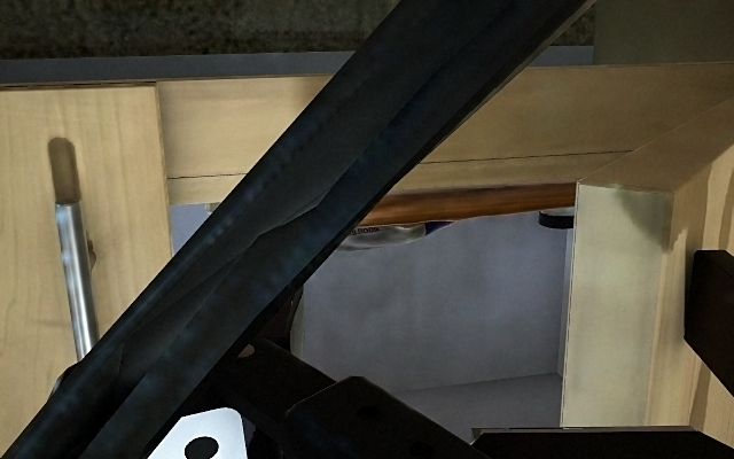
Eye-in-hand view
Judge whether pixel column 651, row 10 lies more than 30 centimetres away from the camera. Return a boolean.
True
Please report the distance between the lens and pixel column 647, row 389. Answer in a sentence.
Pixel column 647, row 389 sits about 14.1 centimetres away.
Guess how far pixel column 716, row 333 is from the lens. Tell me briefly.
About 14.7 centimetres.
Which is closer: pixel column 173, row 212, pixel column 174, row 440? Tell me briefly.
pixel column 174, row 440
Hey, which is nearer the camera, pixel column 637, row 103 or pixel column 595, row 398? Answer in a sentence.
The nearer one is pixel column 595, row 398.
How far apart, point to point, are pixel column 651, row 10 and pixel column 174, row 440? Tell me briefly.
~62.5 centimetres
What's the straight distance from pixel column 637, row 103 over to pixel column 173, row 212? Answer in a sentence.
It comes to 42.2 centimetres.
